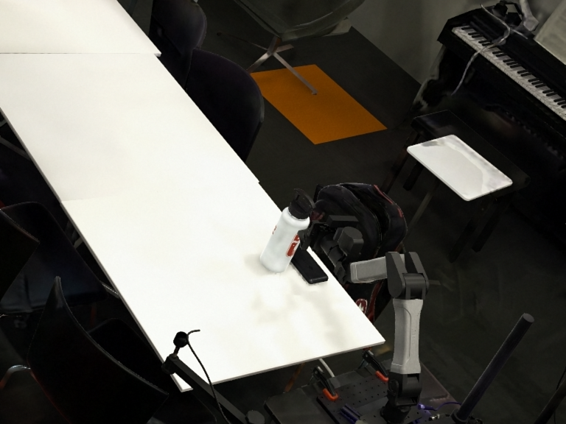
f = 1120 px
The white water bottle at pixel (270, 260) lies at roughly 3.5 m from the camera.
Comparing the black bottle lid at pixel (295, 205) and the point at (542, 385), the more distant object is the point at (542, 385).
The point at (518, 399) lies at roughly 4.7 m from the camera.
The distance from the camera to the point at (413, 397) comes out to 3.0 m.
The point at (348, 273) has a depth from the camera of 3.1 m.
